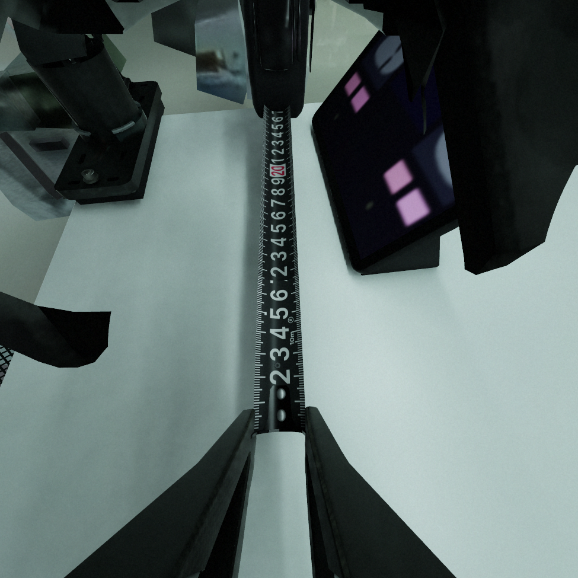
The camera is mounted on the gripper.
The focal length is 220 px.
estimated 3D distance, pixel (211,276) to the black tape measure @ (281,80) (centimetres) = 15.8
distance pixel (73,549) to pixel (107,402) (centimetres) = 6.9
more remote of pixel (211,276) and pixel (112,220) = pixel (112,220)
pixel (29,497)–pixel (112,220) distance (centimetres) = 20.8
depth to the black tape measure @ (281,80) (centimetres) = 16.7
